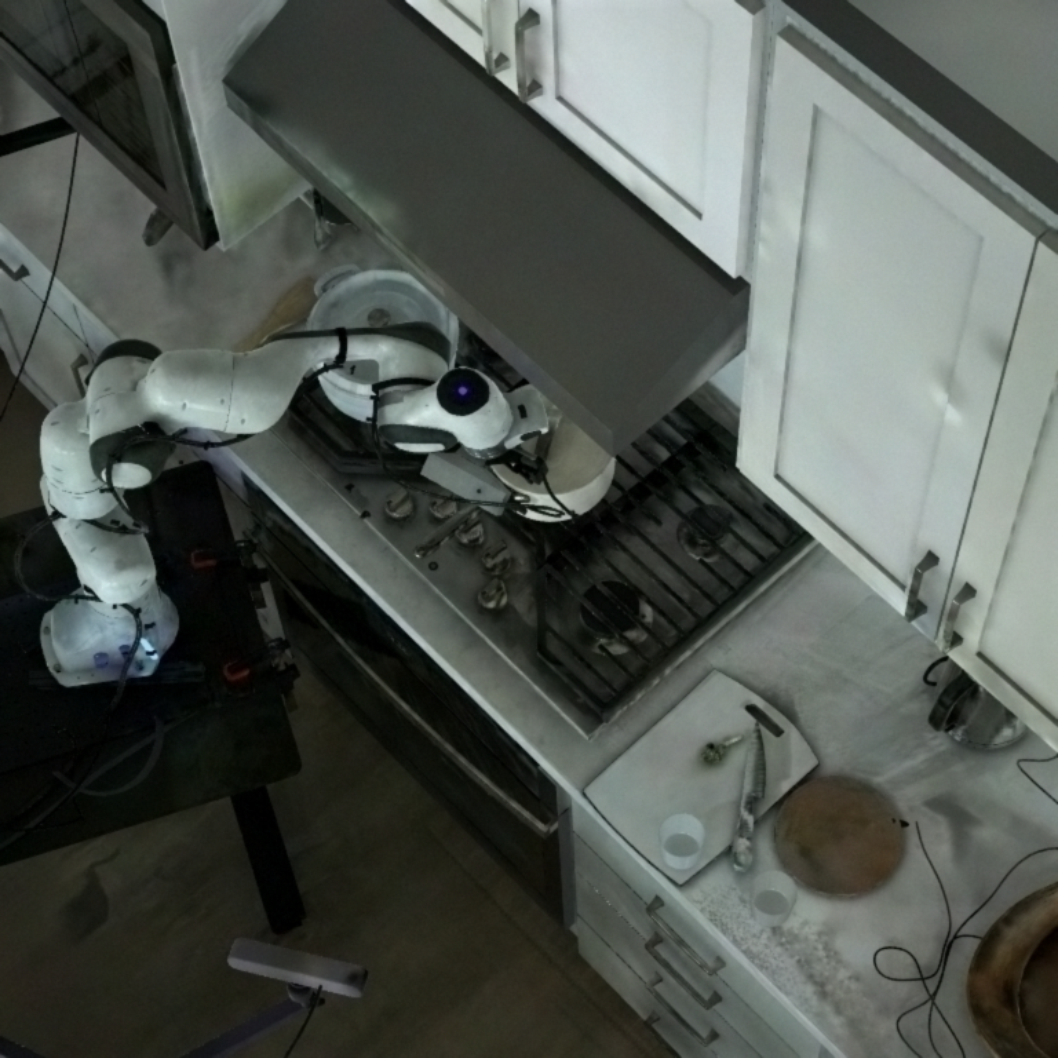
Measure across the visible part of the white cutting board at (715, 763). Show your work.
Actual size ≈ 31.2 cm
Edges: (627, 844), (776, 708)
Apparent size = √((776 − 627)² + (844 − 708)²) = 202 px
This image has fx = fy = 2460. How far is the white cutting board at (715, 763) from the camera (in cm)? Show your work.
Depth = focal length × actual size / apparent size = 2460 × 31.2 / 202 = 380.0 cm
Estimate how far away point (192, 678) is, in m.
3.97
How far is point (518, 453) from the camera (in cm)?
356.8
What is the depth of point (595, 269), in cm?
302.7
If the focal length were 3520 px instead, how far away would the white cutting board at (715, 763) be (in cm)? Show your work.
Depth = focal length × actual size / apparent size = 3520 × 31.2 / 202 = 543.7 cm
